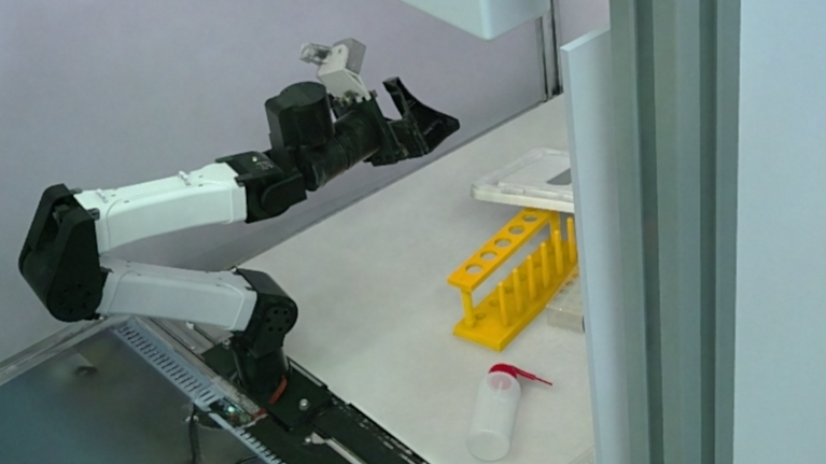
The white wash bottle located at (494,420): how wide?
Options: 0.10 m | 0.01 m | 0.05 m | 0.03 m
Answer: 0.05 m
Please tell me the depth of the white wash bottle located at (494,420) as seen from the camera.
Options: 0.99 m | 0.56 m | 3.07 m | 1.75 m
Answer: 1.75 m
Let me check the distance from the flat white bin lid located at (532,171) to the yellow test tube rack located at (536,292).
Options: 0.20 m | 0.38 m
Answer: 0.20 m
